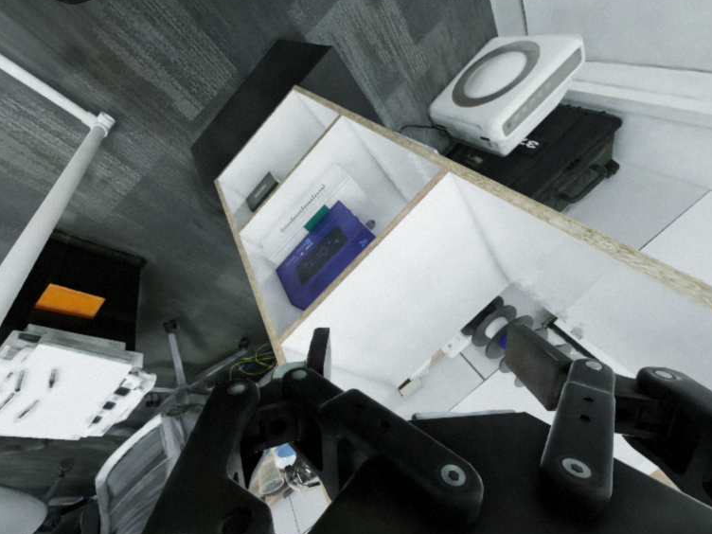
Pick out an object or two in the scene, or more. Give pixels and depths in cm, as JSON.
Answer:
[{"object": "white air purifier", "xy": [495, 117], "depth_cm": 117.7}, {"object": "white box", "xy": [286, 228], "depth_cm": 60.7}]

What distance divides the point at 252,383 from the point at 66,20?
4.371ft

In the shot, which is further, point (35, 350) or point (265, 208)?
point (35, 350)

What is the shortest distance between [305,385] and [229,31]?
1.33 m

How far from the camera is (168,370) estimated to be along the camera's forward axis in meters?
1.69

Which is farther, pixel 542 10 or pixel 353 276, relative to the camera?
pixel 542 10

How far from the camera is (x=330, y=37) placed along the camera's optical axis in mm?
1231

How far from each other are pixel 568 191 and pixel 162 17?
1.59m

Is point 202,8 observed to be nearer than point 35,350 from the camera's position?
No

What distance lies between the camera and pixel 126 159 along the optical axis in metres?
1.16

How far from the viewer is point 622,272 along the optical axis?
23.1 cm

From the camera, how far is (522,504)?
0.06m

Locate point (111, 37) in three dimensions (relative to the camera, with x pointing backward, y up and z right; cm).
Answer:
(-99.6, 65.5, -70.6)

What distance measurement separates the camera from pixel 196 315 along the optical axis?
62.70 inches

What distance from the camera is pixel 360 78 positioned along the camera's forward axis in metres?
1.35

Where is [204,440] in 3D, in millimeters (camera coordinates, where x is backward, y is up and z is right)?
(-75, -42, -36)

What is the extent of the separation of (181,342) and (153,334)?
0.440 feet

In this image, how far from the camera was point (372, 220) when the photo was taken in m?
0.65
